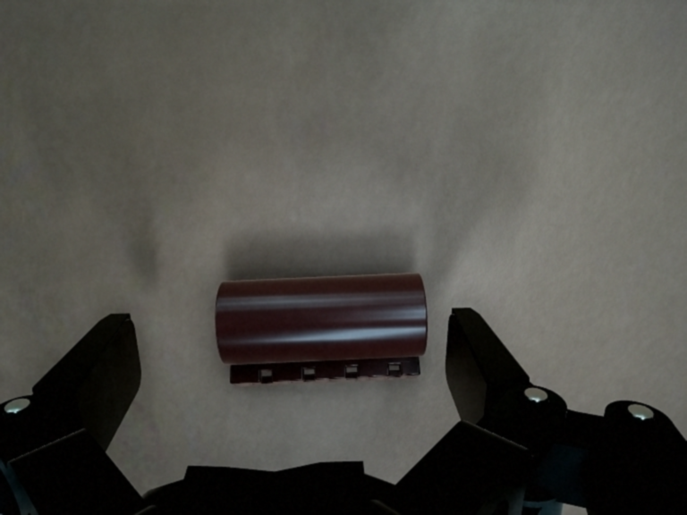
Query: From where this photo was taken, how far away is the dark maroon hollow cylinder at (288, 308), in m?
Result: 0.159
Query: What's the z-distance of the spot at (17, 400) from the camera, in m?
Result: 0.108
Query: Give the depth of the spot at (346, 108) relative to the camera. Report lengths in m.
Result: 0.164
Query: Guess how far the spot at (114, 504) is from the lens. Report lengths in m.
Result: 0.080
Query: Is the separation between the spot at (420, 434) and the camera under 0.3 m?
Result: Yes
